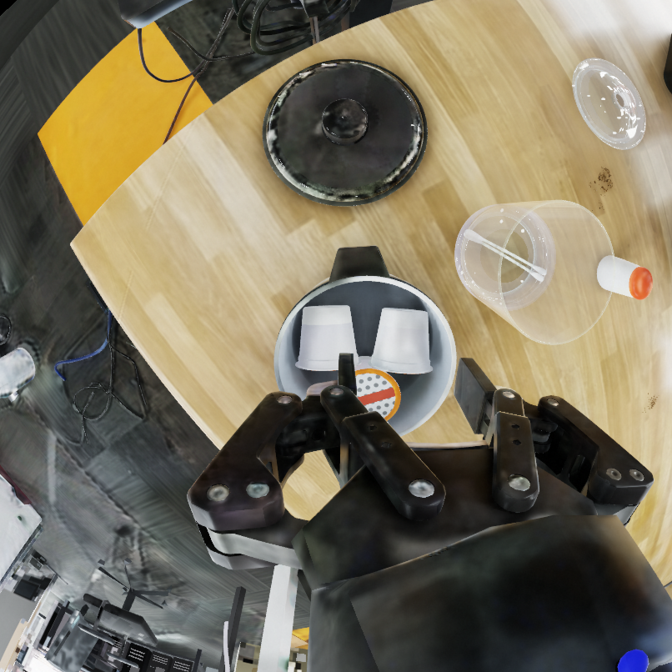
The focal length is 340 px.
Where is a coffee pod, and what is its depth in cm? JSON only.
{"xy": [413, 353], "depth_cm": 24.3}
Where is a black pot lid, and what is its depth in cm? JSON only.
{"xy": [334, 154], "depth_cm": 20.9}
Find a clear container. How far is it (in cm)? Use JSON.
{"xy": [590, 268], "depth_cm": 19.0}
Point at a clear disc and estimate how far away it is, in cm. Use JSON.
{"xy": [614, 117], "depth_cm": 17.9}
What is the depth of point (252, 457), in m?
0.090
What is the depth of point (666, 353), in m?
0.294
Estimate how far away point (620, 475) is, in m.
0.080
